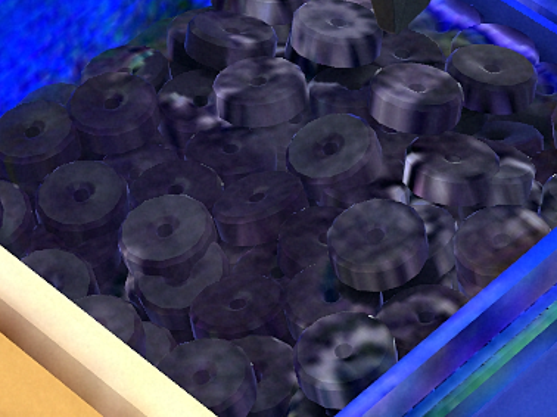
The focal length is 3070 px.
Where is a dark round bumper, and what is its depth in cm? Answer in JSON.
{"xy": [403, 95], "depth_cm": 48.4}
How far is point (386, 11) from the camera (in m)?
0.475
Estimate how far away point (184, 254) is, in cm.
47.3
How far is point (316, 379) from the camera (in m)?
0.443
